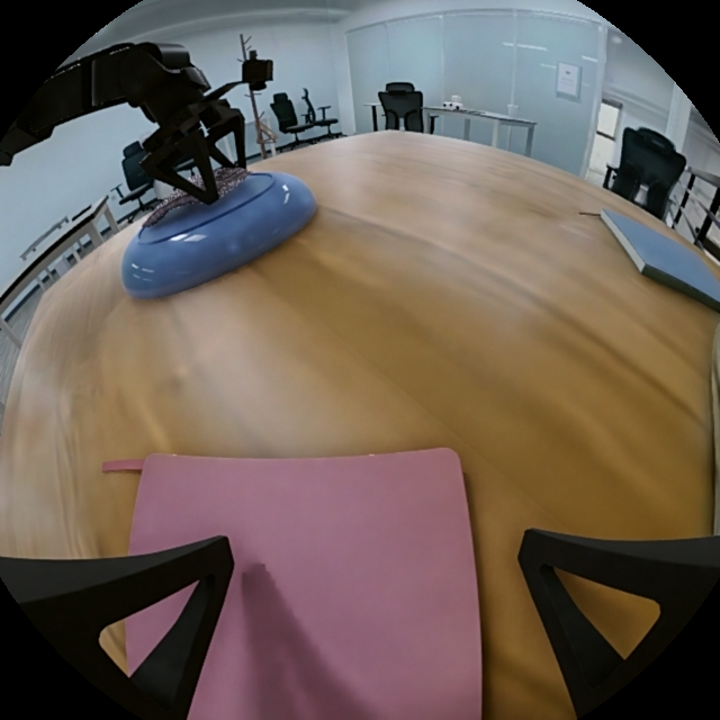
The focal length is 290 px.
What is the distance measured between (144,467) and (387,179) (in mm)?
396

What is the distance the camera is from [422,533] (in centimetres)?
8.5

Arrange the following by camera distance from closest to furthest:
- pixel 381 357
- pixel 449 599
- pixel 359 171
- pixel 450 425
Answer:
1. pixel 449 599
2. pixel 450 425
3. pixel 381 357
4. pixel 359 171

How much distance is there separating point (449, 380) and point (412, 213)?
0.641 ft

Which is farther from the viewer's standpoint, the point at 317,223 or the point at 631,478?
the point at 317,223

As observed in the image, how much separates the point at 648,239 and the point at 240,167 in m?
0.52

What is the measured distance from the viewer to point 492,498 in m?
0.10

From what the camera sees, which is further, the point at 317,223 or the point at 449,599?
the point at 317,223

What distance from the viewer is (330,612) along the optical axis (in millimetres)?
70

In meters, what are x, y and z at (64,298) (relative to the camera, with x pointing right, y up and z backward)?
(-0.461, 0.096, -0.276)

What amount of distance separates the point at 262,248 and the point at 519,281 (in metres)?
0.21

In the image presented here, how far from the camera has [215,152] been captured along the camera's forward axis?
0.851ft

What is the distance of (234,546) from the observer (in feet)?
0.28

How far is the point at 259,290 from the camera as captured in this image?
197 mm

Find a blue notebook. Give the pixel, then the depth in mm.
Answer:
(644,242), 202 mm

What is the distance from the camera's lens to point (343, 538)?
3.42 inches

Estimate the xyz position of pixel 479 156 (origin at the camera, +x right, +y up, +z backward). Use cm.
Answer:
(23.1, 39.1, -42.9)

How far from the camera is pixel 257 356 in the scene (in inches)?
6.24
